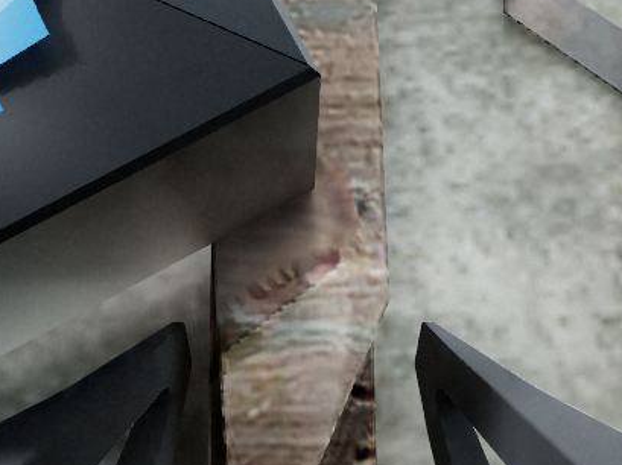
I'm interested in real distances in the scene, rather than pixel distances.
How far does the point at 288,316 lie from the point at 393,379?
0.047 metres

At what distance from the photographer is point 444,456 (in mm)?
75

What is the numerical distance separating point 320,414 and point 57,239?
60 mm

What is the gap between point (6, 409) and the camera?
105 mm

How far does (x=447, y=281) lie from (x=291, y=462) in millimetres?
65

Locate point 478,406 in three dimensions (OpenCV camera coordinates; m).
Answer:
(0.027, 0.028, 0.061)

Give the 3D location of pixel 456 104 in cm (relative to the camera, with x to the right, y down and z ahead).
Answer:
(4.4, -3.9, 11.9)

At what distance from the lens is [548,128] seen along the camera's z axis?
119 millimetres

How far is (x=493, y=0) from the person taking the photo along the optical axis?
0.405ft

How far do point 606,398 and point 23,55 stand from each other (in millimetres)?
149

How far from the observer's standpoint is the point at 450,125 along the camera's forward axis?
0.118m

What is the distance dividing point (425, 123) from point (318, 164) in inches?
1.99

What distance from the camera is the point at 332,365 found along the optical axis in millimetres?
79

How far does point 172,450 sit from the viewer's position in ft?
0.262

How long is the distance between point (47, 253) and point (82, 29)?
0.023 metres

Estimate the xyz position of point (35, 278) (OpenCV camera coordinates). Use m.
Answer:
(-0.034, 0.006, 0.047)

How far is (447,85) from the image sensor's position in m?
0.120

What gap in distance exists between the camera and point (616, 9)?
0.124m
